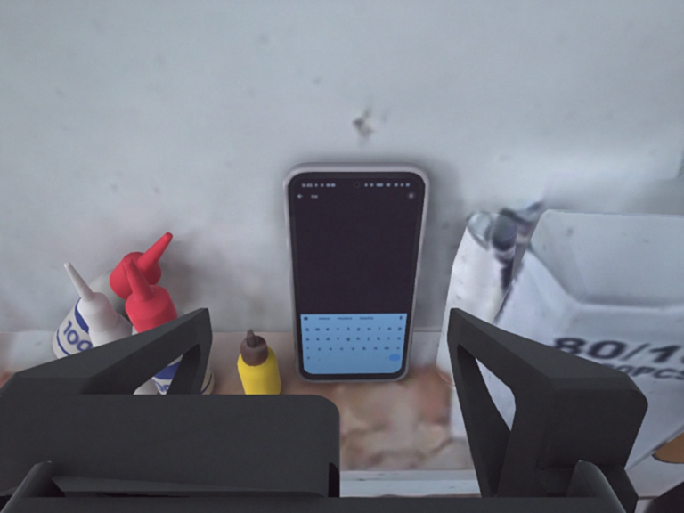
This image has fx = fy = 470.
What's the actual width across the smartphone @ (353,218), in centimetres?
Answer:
8 centimetres
